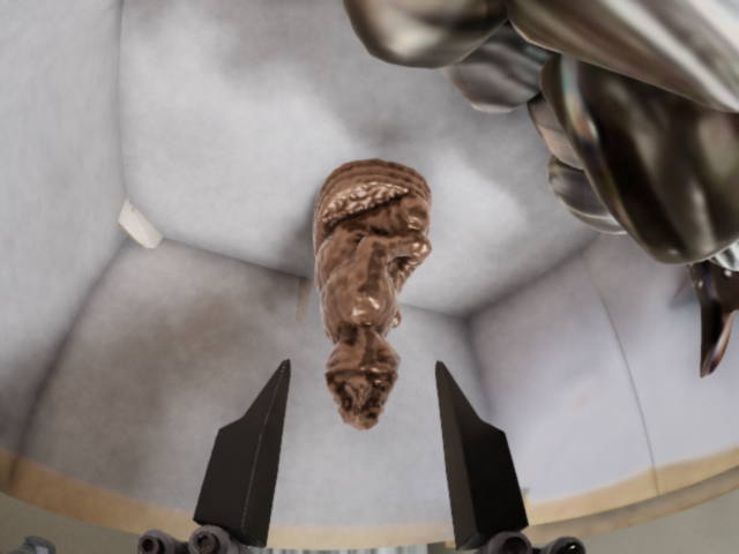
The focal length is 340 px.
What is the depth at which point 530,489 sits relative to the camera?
5.18 inches

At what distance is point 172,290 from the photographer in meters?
0.137

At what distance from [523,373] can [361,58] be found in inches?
6.49

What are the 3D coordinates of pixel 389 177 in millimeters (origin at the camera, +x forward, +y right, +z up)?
(121, 7, 37)

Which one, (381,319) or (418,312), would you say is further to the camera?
(418,312)

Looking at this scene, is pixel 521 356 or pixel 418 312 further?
pixel 418 312

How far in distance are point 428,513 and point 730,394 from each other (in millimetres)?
137

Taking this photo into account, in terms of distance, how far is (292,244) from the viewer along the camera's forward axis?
15.9 centimetres

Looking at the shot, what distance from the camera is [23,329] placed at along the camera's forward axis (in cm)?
7.3

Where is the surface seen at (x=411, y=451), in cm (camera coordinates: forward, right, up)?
(14.3, 2.0, -8.1)

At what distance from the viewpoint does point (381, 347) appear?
10.3 cm

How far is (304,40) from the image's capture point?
0.284 ft

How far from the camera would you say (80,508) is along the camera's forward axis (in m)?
0.067

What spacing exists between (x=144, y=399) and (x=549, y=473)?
0.180 meters

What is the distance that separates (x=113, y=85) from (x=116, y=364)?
0.106 meters

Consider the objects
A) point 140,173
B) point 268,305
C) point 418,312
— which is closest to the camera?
point 140,173

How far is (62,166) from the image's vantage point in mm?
77
